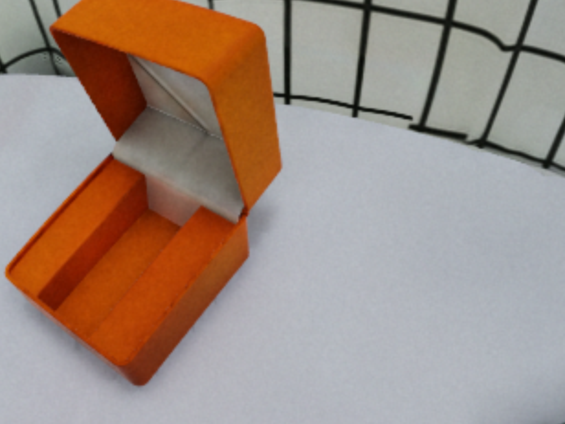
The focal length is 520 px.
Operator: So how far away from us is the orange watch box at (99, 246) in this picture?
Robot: About 29.6 centimetres
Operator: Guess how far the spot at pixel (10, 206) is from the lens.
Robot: About 34.2 centimetres
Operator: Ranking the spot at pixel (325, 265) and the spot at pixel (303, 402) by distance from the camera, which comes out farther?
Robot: The spot at pixel (325, 265)
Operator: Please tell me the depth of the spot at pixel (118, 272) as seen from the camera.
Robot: About 29.6 centimetres
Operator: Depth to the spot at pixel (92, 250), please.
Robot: About 29.1 centimetres
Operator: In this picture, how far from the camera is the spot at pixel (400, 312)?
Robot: About 29.4 centimetres
